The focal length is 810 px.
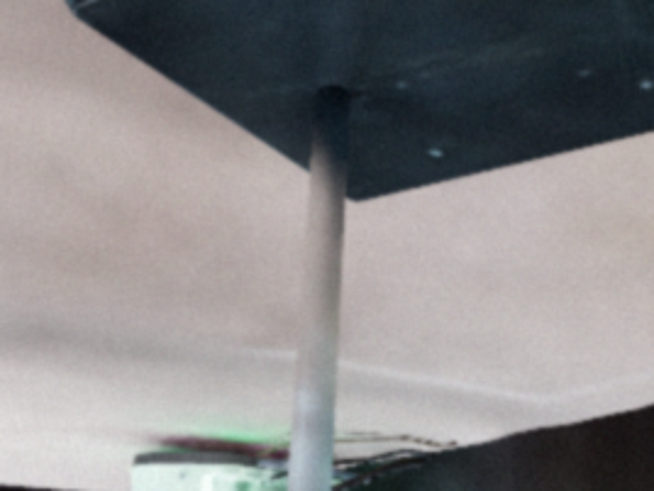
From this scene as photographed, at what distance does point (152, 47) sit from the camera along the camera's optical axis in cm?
19.0

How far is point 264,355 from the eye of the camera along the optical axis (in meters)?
0.540

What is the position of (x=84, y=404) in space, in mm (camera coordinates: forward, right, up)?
(729, -206, -132)

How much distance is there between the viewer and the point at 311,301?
180mm

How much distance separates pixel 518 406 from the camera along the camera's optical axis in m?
0.644

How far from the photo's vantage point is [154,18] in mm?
180

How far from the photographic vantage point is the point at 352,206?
0.317 meters

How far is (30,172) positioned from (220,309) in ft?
0.543

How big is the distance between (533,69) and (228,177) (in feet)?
0.466

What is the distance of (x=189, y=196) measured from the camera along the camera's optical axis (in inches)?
12.54

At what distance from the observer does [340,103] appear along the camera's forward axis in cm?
19.9

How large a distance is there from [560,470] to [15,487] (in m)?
1.036

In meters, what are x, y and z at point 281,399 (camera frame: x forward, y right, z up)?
(0.666, -0.034, -0.119)

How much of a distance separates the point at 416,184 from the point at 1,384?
0.522 metres

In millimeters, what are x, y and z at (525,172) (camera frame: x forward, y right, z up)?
(281, 70, 26)

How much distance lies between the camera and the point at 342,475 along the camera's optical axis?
90.4cm
